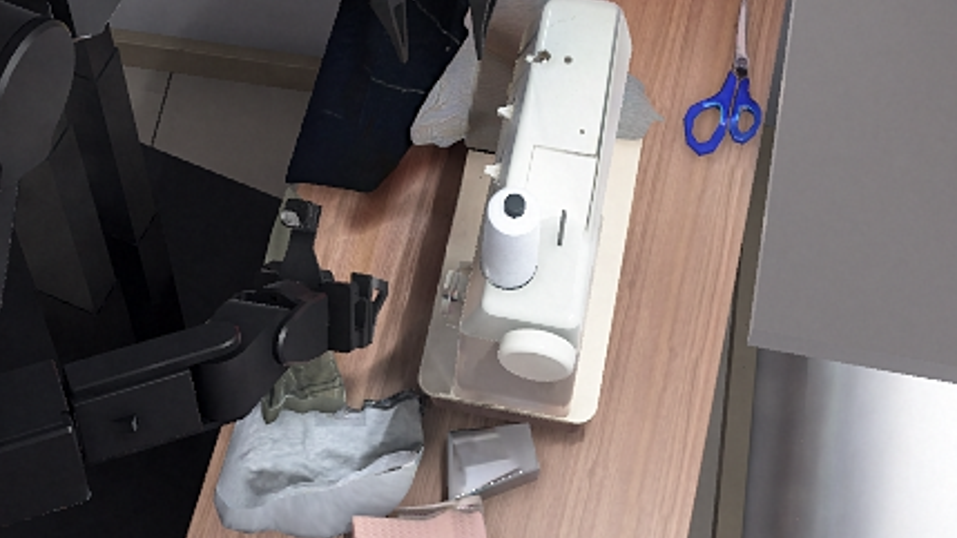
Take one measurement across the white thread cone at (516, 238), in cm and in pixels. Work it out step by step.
True size ≈ 4.7 cm
Edge pixels: (484, 236), (539, 241)
Size in pixels = √((539 - 484)² + (241 - 236)²) = 55 px
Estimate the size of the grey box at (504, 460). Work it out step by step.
True size ≈ 8.6 cm
Edge pixels: (448, 466), (537, 457)
Size in pixels = √((537 - 448)² + (466 - 457)²) = 89 px
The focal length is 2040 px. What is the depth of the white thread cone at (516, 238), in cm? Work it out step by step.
Distance from the camera = focal length · true size / size in pixels = 2040 · 4.7 / 55 = 174.3 cm
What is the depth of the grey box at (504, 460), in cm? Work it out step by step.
Distance from the camera = focal length · true size / size in pixels = 2040 · 8.6 / 89 = 197.1 cm
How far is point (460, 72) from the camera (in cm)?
216.2
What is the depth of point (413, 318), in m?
2.076
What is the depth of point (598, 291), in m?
2.028
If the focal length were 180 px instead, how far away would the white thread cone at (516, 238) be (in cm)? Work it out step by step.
Distance from the camera = focal length · true size / size in pixels = 180 · 4.7 / 55 = 15.4 cm
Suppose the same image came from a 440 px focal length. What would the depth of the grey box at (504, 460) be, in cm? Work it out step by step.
Distance from the camera = focal length · true size / size in pixels = 440 · 8.6 / 89 = 42.5 cm
